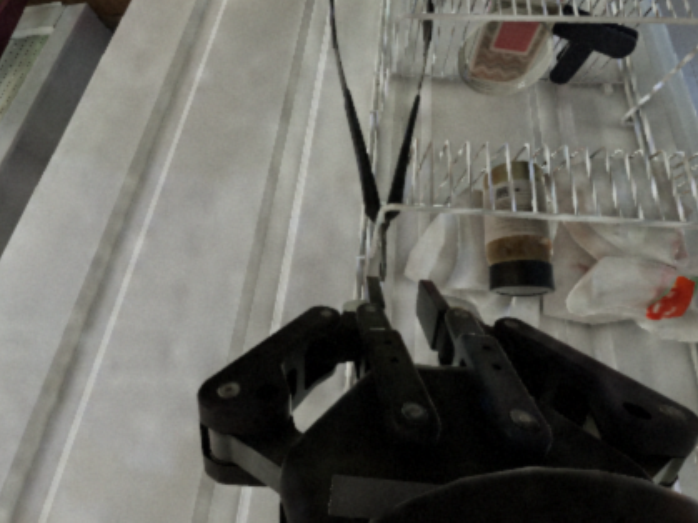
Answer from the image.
how much to nudge the hand left or right for the clear container at (477,87) Right: 0.130m.
how much to nudge the hand left or right for the point at (259,240) Left: 0.131m.
how much to nudge the hand left or right for the point at (170,427) Left: 0.195m.
how much to nudge the hand left or right for the point at (129,147) Left: 0.310m.
How far back from the lens is the clear container at (477,87)? 0.367m.
